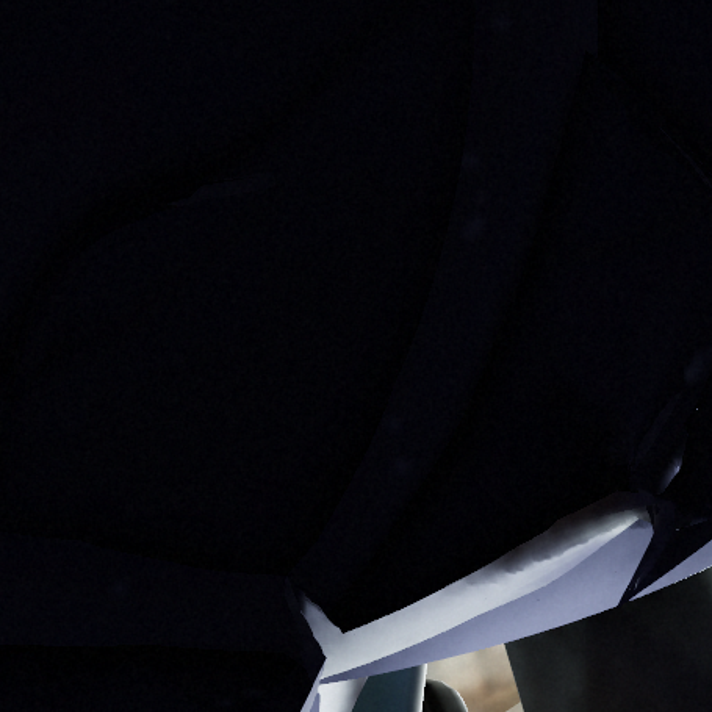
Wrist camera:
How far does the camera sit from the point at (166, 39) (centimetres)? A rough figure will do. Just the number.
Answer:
4
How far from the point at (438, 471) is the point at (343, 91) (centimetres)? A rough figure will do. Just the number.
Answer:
3
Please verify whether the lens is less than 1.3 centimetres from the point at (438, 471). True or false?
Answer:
False.
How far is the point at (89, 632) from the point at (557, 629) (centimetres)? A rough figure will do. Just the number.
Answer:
3
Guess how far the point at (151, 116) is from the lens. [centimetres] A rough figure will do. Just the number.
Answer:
4
